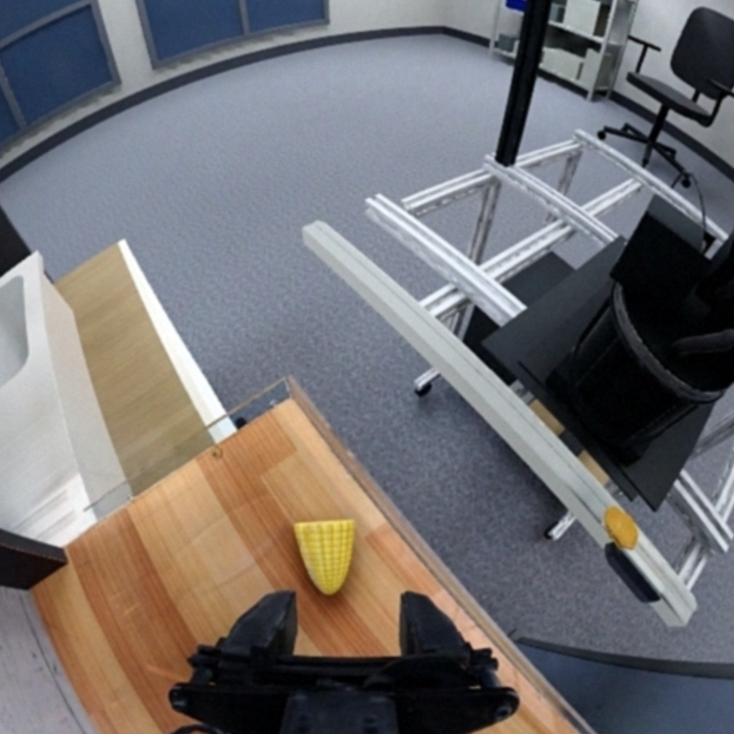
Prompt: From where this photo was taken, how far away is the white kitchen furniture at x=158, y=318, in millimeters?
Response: The camera is 445 mm from the white kitchen furniture at x=158, y=318.

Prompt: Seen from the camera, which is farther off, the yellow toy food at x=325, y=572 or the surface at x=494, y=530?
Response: The more distant is the surface at x=494, y=530.

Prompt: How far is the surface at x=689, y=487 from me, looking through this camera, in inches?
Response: Depth: 9.1 in.

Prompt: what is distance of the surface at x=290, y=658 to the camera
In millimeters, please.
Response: Looks like 103 mm.

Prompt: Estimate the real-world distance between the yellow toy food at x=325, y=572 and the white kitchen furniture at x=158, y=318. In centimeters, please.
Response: Roughly 39.0 cm in a straight line.

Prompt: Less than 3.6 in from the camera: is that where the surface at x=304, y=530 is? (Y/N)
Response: N.

